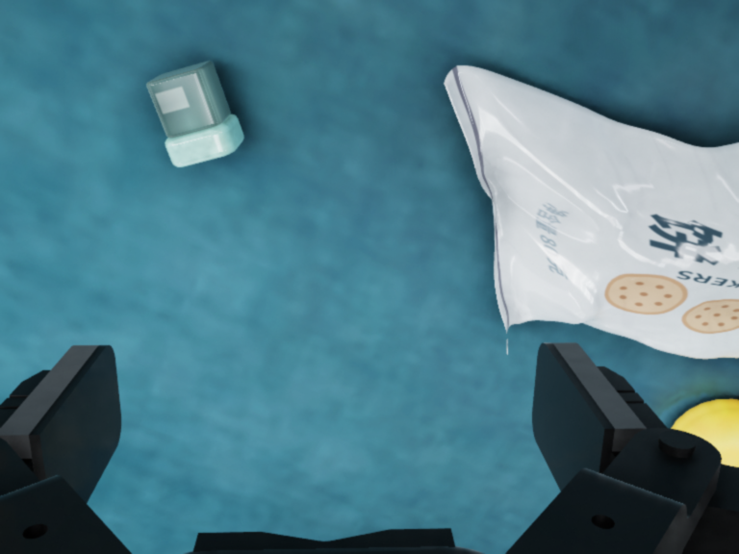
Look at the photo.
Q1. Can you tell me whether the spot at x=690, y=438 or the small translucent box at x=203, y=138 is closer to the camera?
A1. The spot at x=690, y=438 is nearer the lens.

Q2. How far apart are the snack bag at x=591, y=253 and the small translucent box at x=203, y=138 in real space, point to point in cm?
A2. Approximately 14.8 cm.

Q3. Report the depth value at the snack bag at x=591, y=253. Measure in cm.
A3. Roughly 26.5 cm from the viewpoint.

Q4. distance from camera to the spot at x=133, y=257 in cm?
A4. Maybe 31.0 cm.

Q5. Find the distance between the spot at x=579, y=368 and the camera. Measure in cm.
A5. 13.2 cm or so.

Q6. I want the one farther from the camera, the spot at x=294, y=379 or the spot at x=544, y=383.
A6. The spot at x=294, y=379 is more distant.

